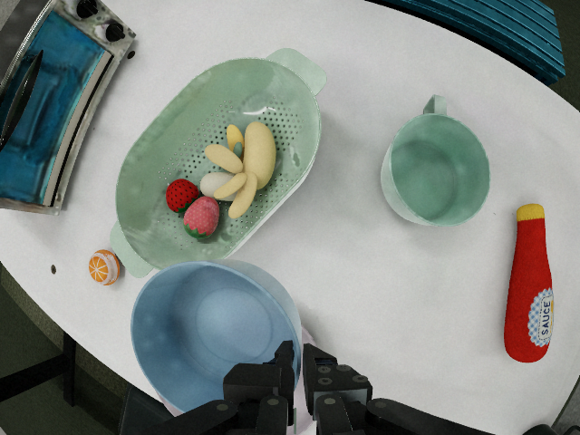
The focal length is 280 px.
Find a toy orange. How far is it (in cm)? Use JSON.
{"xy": [107, 268], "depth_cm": 35.2}
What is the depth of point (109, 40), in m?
0.346
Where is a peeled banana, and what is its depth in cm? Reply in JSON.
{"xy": [249, 162], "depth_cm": 32.5}
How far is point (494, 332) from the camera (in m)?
0.314
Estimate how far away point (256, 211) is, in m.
0.365
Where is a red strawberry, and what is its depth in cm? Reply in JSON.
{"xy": [181, 194], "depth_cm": 33.2}
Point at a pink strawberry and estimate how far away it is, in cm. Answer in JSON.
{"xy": [200, 218], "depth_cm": 32.6}
